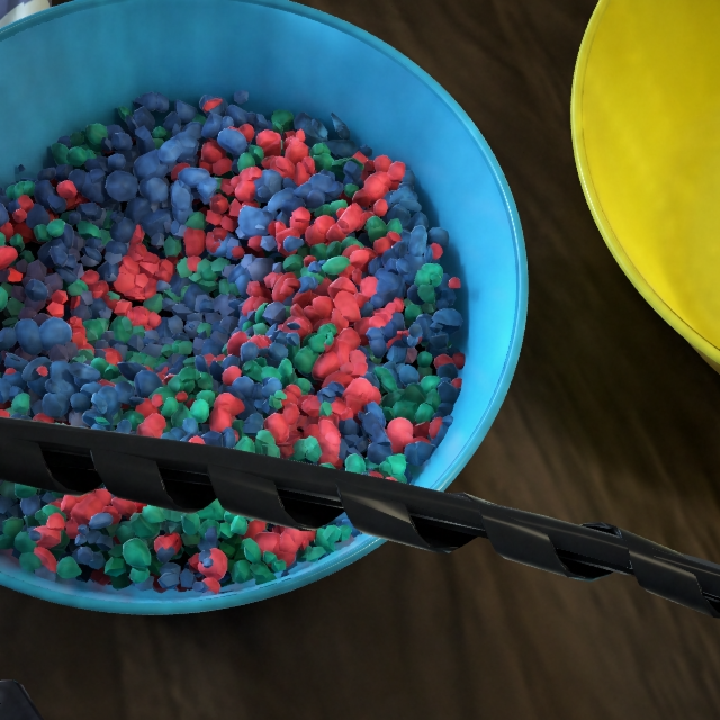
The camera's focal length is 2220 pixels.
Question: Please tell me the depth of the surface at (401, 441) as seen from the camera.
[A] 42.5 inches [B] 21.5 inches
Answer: [B]

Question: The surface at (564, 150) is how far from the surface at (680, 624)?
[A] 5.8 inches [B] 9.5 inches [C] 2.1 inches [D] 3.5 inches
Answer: [A]

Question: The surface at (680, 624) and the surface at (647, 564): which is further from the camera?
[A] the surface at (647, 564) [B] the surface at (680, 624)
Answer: [B]

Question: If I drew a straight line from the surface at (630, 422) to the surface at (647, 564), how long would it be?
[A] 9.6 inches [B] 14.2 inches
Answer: [A]

